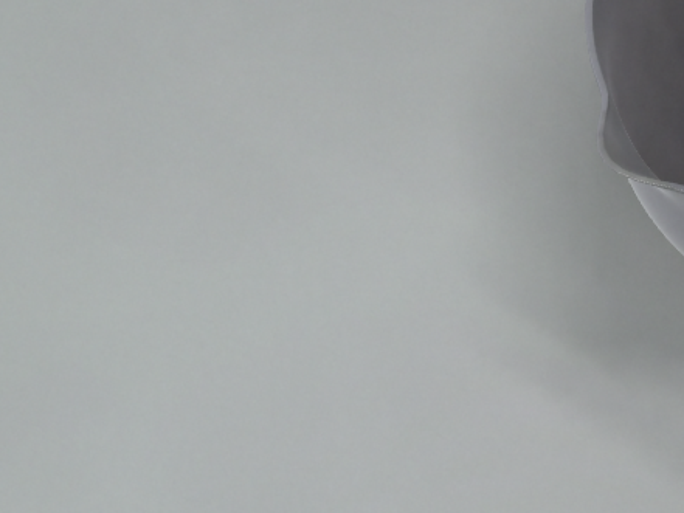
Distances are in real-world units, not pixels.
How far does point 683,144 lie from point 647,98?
28 millimetres

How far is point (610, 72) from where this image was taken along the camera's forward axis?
1.488 m

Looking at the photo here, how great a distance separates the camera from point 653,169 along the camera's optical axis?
152.2cm

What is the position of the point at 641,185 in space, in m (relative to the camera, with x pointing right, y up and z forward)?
(0.113, 0.027, 1.456)

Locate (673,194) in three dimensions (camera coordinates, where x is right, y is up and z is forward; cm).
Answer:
(12.2, 2.3, 141.7)

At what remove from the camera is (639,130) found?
4.995ft

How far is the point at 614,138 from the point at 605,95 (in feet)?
0.057

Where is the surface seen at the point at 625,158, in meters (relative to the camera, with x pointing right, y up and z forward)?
(0.105, 0.036, 1.423)

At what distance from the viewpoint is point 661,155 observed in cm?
153.2

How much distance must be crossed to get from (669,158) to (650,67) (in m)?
0.037

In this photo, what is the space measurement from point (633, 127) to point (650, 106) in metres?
0.021

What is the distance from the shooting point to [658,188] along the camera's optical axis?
1.434 meters

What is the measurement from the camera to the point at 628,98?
1.518 meters

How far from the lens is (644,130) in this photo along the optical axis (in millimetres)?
1526

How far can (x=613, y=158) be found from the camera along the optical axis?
1415 mm

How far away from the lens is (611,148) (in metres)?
1.421
